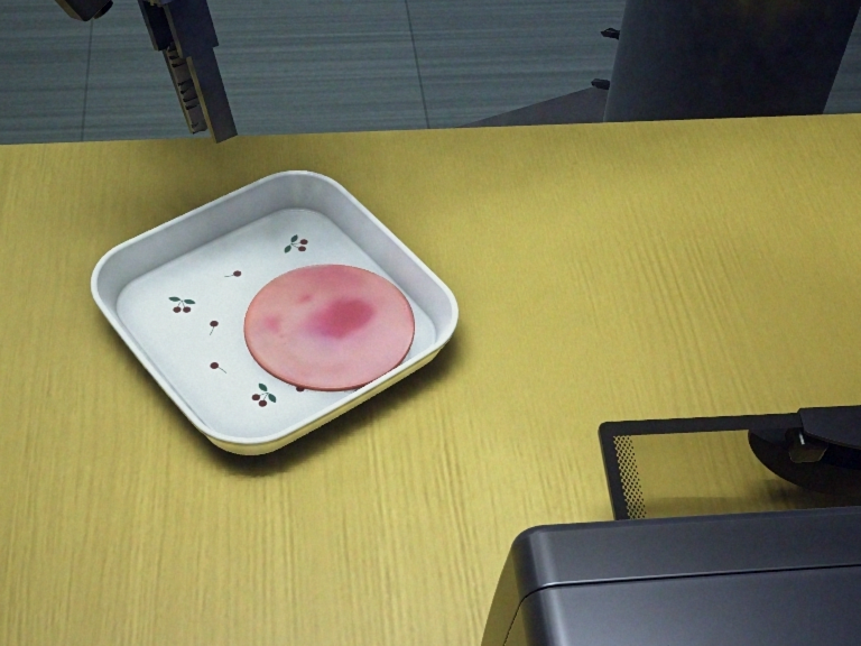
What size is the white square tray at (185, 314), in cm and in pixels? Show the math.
Real span ≈ 14.6 cm
Edges: (150, 375), (394, 235)
Apparent span = √((394 − 150)² + (375 − 235)²) = 281 px
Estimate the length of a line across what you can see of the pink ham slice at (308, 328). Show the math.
Real span ≈ 8.5 cm
Edges: (243, 328), (414, 328)
Apparent span = 414 − 243 = 171 px
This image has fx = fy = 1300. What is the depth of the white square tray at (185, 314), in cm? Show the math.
Depth = focal length × real span ÷ apparent span = 1300 × 14.6 ÷ 281 = 67.5 cm
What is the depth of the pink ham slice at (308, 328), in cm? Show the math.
Depth = focal length × real span ÷ apparent span = 1300 × 8.5 ÷ 171 = 64.6 cm
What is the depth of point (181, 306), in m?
0.653
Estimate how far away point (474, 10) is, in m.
2.116
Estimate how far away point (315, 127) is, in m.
1.903
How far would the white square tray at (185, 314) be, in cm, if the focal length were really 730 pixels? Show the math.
Depth = focal length × real span ÷ apparent span = 730 × 14.6 ÷ 281 = 37.9 cm
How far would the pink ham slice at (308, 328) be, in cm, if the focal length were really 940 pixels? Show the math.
Depth = focal length × real span ÷ apparent span = 940 × 8.5 ÷ 171 = 46.7 cm
